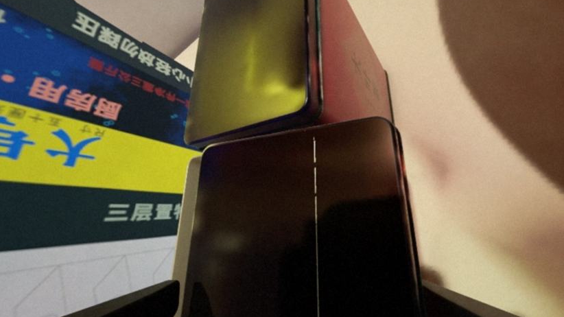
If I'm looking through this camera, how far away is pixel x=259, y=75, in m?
Roughly 0.113 m from the viewpoint.
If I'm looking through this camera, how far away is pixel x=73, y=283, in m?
Roughly 0.204 m from the viewpoint.
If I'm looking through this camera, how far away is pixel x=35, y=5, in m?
Roughly 0.201 m from the viewpoint.
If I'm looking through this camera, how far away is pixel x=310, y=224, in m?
Roughly 0.080 m from the viewpoint.
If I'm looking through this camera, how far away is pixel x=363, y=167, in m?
Roughly 0.074 m from the viewpoint.
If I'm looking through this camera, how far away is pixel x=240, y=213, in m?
Roughly 0.097 m from the viewpoint.
